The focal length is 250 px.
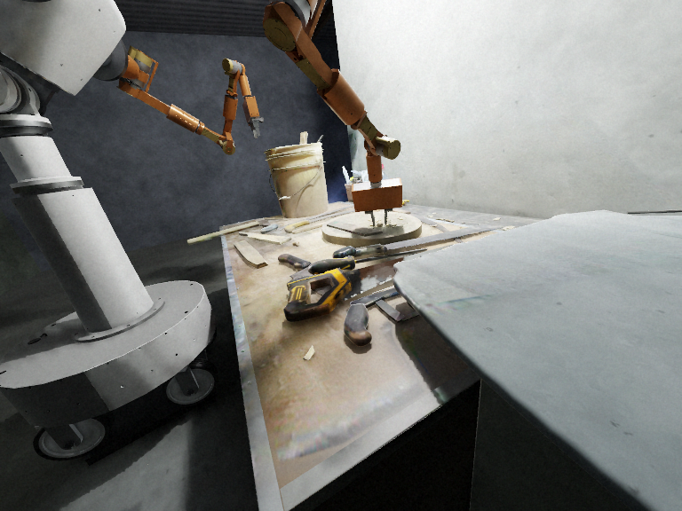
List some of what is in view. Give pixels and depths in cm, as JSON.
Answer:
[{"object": "hand saw", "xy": [350, 285], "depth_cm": 54.9}]

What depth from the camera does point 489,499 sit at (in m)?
0.332

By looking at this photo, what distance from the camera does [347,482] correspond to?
0.809 ft

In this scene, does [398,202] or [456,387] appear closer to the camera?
[456,387]

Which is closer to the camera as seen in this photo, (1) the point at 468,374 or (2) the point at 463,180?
(1) the point at 468,374

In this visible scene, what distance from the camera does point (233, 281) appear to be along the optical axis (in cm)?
70.1

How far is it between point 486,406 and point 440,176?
3.398ft

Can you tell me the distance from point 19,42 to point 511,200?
4.466 feet

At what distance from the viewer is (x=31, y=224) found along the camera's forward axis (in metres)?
0.648

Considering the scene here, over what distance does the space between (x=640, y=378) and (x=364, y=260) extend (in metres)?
0.493

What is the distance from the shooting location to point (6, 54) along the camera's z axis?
0.529m

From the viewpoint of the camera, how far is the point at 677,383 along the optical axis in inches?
7.74

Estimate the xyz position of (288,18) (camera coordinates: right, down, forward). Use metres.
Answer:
(-0.083, -0.372, 0.389)

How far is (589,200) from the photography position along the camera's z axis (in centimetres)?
70.0

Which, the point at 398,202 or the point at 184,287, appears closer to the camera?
the point at 398,202

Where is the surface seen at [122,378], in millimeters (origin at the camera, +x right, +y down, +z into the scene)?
(-585, 329, 664)

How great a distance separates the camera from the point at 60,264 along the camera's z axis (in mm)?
688

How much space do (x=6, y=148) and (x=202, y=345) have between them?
0.711m
